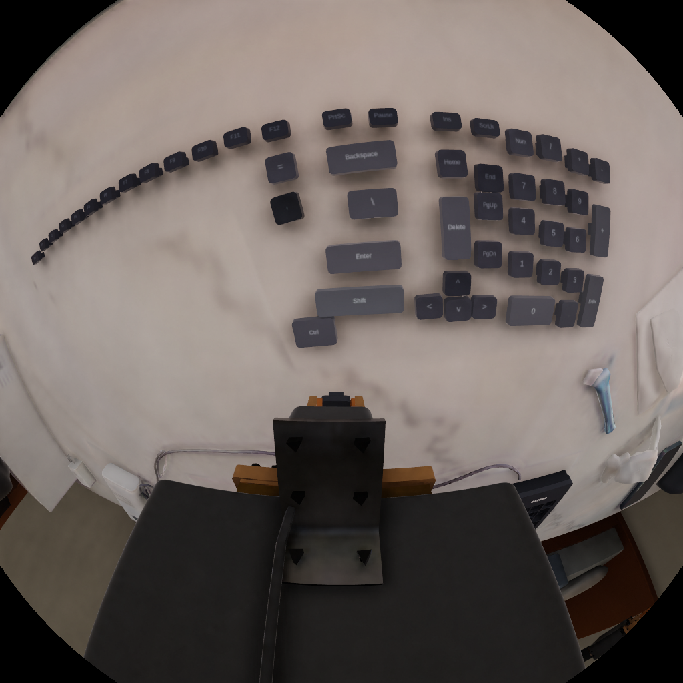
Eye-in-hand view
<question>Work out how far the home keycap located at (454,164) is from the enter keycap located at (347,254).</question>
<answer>7.6 cm.</answer>
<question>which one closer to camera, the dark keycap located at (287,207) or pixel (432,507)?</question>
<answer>Pixel (432,507).</answer>
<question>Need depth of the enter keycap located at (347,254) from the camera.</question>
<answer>14.3 cm.</answer>
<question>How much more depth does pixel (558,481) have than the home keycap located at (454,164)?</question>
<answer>10.3 cm.</answer>
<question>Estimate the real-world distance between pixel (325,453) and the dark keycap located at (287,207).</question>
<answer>12.2 cm.</answer>
